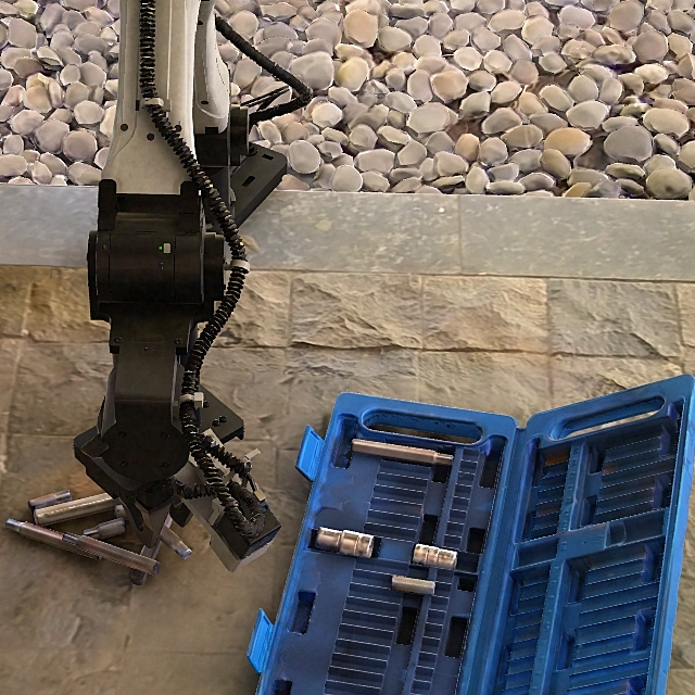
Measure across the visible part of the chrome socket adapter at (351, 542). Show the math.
Physical span ≈ 4.1 cm
Edge pixels: (316, 537), (373, 546)
Apparent span = √((373 - 316)² + (546 - 537)²) = 58 px
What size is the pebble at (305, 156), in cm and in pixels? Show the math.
Physical span ≈ 2.8 cm
Edge pixels: (288, 156), (320, 156)
Apparent span = 320 - 288 = 32 px
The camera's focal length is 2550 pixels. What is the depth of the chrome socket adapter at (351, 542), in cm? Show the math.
Depth = focal length · physical span / apparent span = 2550 · 4.1 / 58 = 180.3 cm
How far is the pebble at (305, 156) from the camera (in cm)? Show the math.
Depth = focal length · physical span / apparent span = 2550 · 2.8 / 32 = 223.1 cm
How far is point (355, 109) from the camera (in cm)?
235.0
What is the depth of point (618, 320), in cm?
199.6
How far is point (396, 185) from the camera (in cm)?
228.2
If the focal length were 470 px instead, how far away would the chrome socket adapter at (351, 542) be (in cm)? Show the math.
Depth = focal length · physical span / apparent span = 470 · 4.1 / 58 = 33.2 cm
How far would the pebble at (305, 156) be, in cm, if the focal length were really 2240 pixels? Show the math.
Depth = focal length · physical span / apparent span = 2240 · 2.8 / 32 = 196.0 cm
